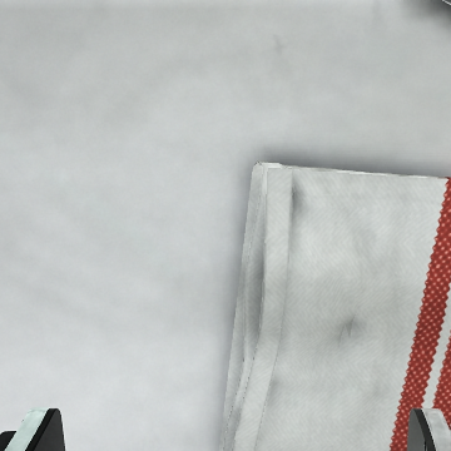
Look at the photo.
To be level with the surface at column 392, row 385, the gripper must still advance sixty-nine millimetres.
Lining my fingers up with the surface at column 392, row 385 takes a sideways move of fifty-two millimetres right.
